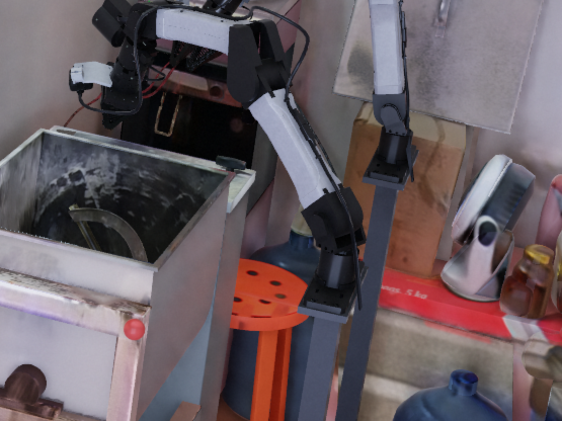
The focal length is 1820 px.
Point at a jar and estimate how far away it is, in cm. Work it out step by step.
Pixel: (524, 283)
Opposite edges: (519, 316), (532, 266)
Apparent size = √((532 - 519)² + (316 - 266)²) = 52 px
True size ≈ 10.8 cm
Depth = focal length × true size / apparent size = 1820 × 10.8 / 52 = 378.0 cm
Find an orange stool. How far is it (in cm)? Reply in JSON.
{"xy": [273, 290], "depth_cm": 380.6}
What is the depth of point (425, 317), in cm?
380.8
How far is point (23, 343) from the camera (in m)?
2.96
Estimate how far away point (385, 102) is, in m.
3.48
